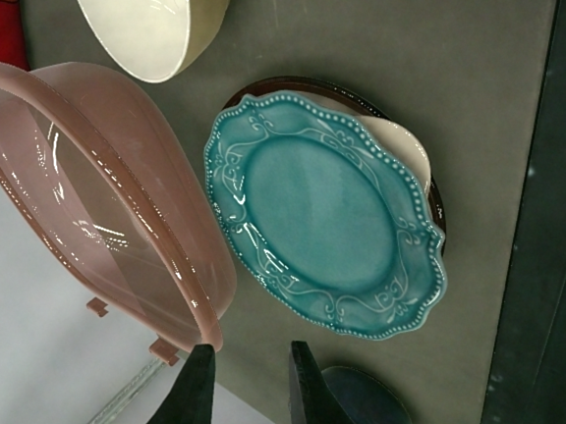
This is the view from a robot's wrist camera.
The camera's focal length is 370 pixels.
camera-to-teal scalloped plate seen at (382, 258) distance: 26.4 cm
the spot at (393, 127)/the spot at (519, 355) farther from lens: the spot at (519, 355)
more distant: the spot at (469, 22) or the translucent pinkish plastic basin seen at (77, 127): the translucent pinkish plastic basin seen at (77, 127)
3D dist the translucent pinkish plastic basin seen at (77, 127) to the teal scalloped plate seen at (382, 258): 23.5 cm
additional distance the spot at (101, 412) beyond the spot at (444, 166): 62.5 cm
